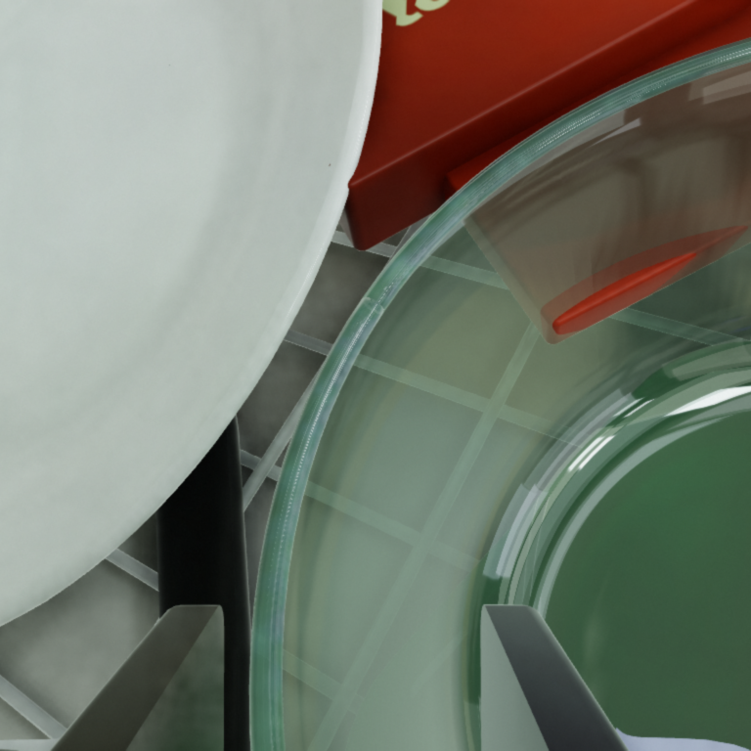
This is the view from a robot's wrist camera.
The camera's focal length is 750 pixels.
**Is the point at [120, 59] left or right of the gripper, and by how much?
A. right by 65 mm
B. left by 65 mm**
B

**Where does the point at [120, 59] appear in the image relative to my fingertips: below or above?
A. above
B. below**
A

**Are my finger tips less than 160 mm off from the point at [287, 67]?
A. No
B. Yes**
B

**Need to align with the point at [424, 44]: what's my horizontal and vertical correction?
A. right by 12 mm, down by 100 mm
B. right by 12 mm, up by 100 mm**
B

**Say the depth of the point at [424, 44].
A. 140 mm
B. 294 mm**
A

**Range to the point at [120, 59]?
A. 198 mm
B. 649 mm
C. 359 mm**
A

